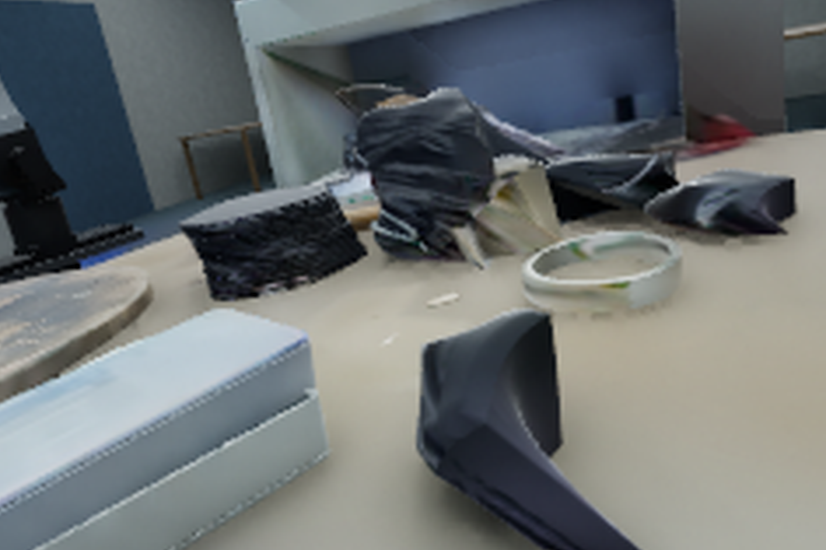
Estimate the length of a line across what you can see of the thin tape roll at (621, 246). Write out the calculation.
Physical size ~ 8.0 cm
Opposite edges: (522, 280), (682, 264)
Size in pixels = sqrt((682 - 522)**2 + (280 - 264)**2) = 161 px
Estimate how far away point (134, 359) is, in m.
0.224
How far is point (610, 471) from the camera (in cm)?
18.7
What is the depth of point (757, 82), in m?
0.662
